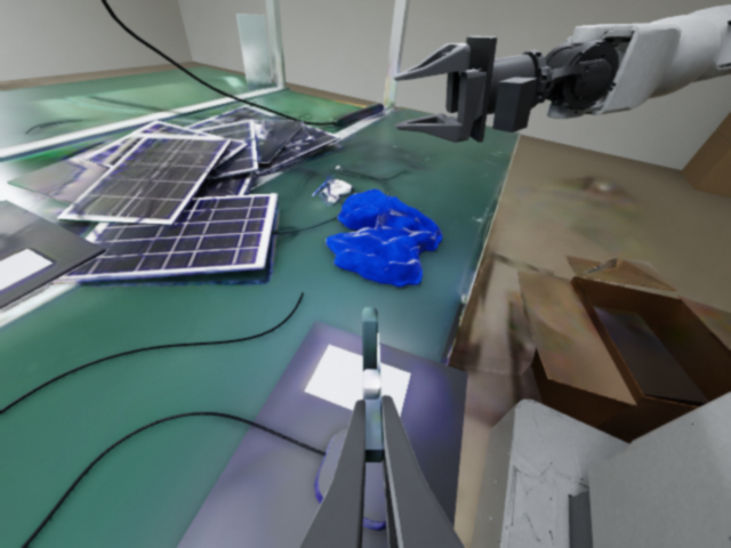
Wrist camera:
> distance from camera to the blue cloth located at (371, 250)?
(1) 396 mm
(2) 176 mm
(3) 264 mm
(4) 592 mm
(1) 396 mm
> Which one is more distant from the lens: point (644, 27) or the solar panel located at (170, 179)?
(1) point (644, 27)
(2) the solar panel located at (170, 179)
(2) the solar panel located at (170, 179)
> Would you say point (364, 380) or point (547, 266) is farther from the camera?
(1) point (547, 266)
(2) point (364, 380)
(1) point (547, 266)
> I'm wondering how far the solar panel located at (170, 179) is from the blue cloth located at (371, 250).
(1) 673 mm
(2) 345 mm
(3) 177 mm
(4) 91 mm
(2) 345 mm
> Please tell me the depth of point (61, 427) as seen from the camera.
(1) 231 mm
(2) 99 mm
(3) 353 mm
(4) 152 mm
(1) 231 mm
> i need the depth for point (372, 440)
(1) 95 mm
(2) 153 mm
(1) 95 mm
